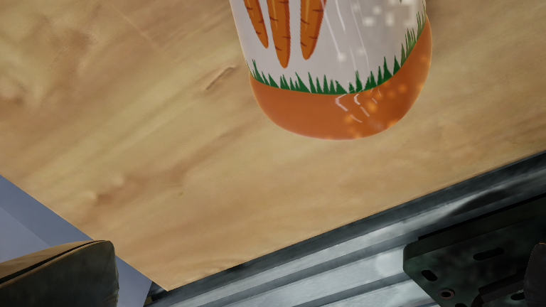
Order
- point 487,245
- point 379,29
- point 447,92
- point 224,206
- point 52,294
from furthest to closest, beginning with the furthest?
1. point 224,206
2. point 487,245
3. point 447,92
4. point 379,29
5. point 52,294

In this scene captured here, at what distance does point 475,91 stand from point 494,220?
73 mm

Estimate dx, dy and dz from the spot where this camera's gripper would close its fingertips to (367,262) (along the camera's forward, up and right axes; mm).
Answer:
(227, -48, 44)

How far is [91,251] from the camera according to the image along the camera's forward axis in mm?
107

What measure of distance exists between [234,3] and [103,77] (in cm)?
12.2

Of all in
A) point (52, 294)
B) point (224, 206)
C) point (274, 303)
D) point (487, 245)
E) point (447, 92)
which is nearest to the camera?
point (52, 294)

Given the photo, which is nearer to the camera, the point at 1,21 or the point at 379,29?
the point at 379,29

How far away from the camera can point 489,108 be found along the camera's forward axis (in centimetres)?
25.6

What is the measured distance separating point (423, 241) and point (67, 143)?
0.647 ft

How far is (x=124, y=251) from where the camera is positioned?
384 millimetres

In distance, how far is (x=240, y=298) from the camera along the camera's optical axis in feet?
1.339

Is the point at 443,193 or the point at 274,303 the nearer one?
the point at 443,193

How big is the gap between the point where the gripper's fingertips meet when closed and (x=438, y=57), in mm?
147

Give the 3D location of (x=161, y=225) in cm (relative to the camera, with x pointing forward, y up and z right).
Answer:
(35.7, -4.4, -6.8)

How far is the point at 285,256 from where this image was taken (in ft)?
1.200

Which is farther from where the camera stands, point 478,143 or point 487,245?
point 487,245

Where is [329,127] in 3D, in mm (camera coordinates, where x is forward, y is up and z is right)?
(193, 8, 18)

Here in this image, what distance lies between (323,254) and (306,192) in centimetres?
5.2

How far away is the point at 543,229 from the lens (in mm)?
277

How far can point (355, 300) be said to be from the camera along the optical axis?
376 mm

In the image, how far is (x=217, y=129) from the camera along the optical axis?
29.3cm

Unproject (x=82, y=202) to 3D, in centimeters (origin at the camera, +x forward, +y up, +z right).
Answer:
(35.5, -3.0, -11.4)

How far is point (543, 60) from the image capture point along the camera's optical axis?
0.773ft

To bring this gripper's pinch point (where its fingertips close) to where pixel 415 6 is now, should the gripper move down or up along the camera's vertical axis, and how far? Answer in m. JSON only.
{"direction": "up", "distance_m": 0.062}

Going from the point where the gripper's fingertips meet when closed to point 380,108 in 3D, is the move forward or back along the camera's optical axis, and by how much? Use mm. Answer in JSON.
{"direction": "forward", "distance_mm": 67}

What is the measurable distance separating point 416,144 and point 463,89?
0.037m
